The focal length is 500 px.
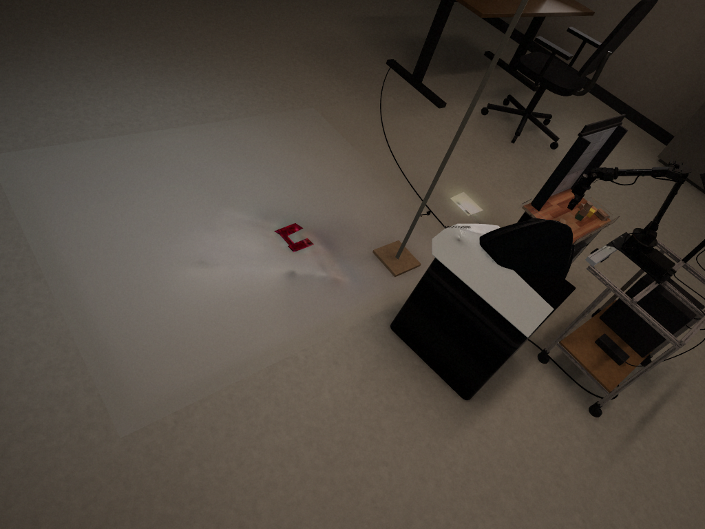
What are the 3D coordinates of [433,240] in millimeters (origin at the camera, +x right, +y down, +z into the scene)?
(307, -90, 1884)

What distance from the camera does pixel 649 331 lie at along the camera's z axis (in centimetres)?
218.3

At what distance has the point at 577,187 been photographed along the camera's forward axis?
6.642 ft

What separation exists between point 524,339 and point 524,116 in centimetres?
258.1

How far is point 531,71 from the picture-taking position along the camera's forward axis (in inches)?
135.90

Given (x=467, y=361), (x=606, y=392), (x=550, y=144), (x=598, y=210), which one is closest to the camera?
(x=467, y=361)

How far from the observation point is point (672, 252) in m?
2.22

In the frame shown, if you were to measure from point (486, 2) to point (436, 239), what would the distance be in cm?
229.5

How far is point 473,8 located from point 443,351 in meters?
2.37

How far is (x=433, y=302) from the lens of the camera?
6.354ft

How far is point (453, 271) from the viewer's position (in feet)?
5.90

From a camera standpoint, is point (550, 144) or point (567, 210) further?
point (550, 144)

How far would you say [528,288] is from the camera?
1.85 m

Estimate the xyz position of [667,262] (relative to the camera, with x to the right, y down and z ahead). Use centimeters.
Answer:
(125.5, -0.7, 197.9)

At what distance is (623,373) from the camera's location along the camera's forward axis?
2.15 meters

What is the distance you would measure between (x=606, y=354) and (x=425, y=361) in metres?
0.82

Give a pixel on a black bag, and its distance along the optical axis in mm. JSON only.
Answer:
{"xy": [520, 251], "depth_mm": 1871}

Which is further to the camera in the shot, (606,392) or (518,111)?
(518,111)
